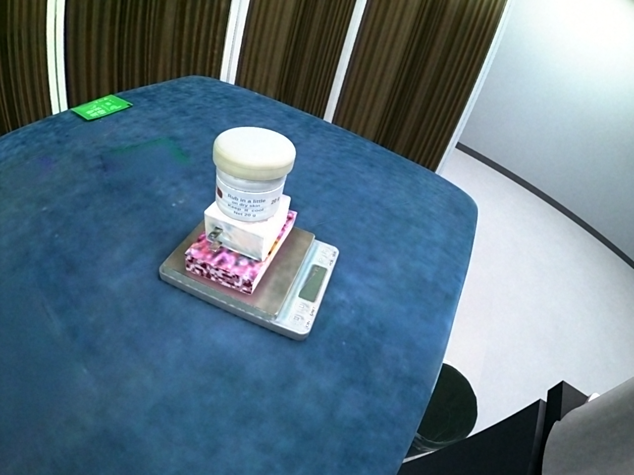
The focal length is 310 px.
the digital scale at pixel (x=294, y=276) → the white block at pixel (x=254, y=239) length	54 millimetres
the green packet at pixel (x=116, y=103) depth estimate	459 millimetres
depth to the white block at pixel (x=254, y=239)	210 millimetres
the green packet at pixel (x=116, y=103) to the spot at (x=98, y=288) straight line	434 millimetres
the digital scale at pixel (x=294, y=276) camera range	247 millimetres
